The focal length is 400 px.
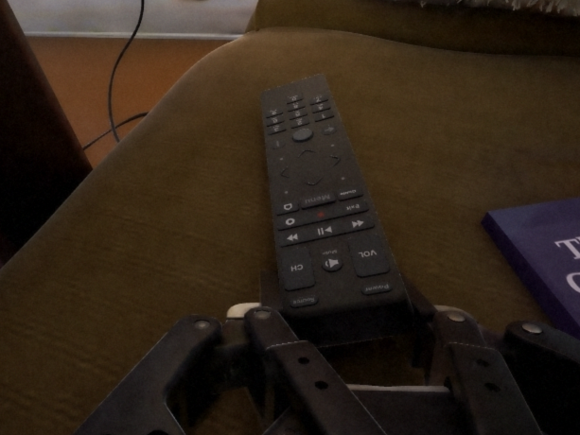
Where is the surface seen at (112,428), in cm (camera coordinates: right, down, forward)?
(-3.6, 4.2, 7.2)

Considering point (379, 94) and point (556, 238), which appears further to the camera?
point (379, 94)

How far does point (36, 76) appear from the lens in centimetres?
24.6

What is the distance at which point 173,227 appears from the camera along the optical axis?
20.2 cm

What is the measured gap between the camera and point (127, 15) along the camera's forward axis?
155.4 centimetres

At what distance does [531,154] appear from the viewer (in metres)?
0.263

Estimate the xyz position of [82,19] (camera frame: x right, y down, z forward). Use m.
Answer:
(-0.897, -0.850, 1.611)

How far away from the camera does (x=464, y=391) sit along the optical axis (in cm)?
8.9

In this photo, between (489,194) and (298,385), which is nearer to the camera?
(298,385)

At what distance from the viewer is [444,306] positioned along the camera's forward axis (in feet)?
0.479

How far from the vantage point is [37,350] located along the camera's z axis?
154 millimetres

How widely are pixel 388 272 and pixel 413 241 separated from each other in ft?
0.219

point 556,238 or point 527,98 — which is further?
point 527,98

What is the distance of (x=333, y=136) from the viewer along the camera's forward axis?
21.0cm

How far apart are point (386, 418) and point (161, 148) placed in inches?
8.53

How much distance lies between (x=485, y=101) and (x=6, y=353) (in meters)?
0.329

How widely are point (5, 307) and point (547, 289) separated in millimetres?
246

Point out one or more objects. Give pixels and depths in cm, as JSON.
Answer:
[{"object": "dark grey remote", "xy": [325, 280], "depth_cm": 14.7}]
